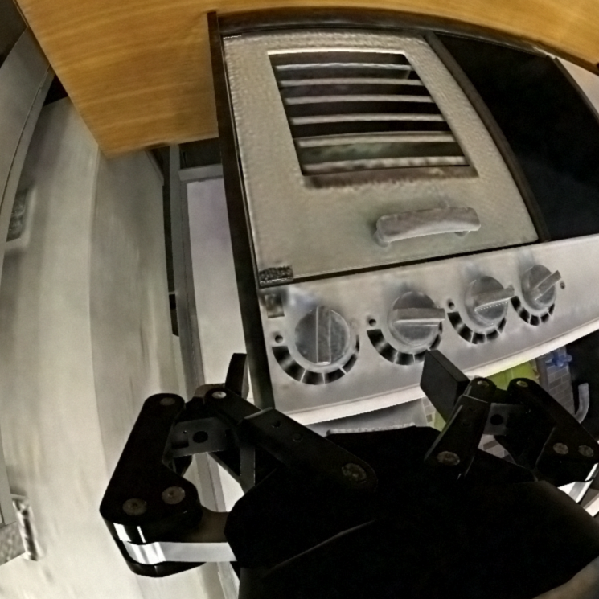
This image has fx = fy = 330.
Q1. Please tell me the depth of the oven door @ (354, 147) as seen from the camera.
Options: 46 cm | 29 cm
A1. 29 cm

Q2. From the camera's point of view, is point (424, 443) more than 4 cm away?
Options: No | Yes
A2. Yes

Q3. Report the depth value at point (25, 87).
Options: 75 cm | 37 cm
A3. 37 cm

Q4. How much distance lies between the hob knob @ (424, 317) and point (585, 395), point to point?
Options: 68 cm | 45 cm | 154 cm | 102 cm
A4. 45 cm

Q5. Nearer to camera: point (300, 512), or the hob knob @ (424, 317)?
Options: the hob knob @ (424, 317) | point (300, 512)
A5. point (300, 512)

